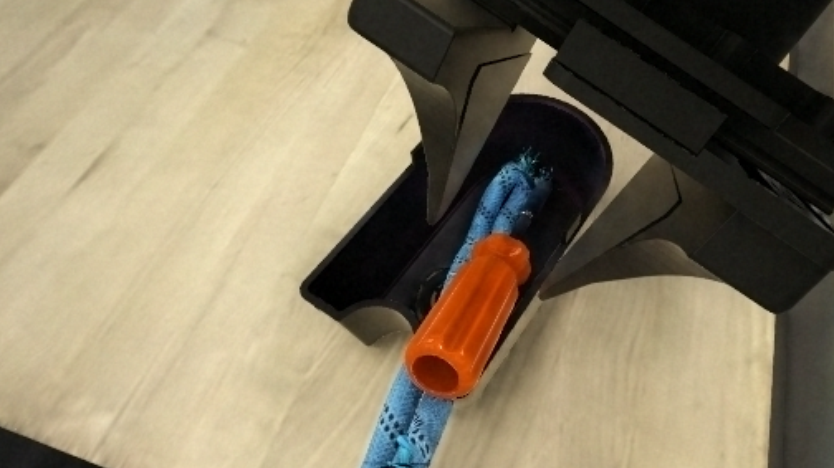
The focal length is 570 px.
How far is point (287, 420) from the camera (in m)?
0.291
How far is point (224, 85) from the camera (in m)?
0.427
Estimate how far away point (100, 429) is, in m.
0.292
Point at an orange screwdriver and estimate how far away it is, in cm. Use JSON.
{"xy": [450, 374], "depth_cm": 21.8}
